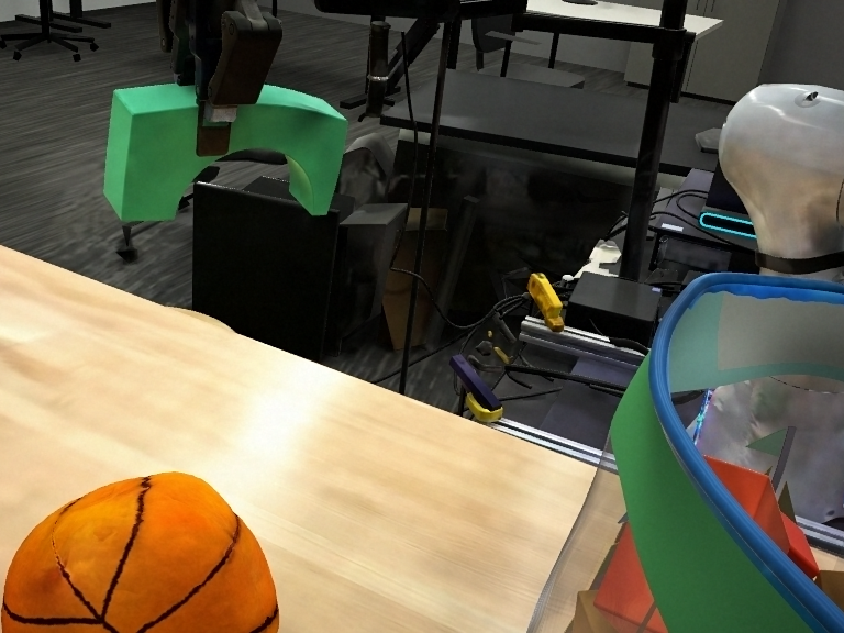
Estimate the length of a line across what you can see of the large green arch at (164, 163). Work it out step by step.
Real size ≈ 8.2 cm
Edges: (164, 84), (164, 219)
Size in the image = 219 − 84 = 135 px
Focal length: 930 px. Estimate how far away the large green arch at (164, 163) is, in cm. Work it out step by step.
Distance from the camera = focal length × real size ÷ size in the image = 930 × 8.2 ÷ 135 = 56.5 cm
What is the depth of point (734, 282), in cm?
38.4
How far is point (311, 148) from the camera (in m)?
0.606
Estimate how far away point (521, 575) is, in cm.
63.9
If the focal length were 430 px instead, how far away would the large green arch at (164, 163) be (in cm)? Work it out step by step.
Distance from the camera = focal length × real size ÷ size in the image = 430 × 8.2 ÷ 135 = 26.1 cm
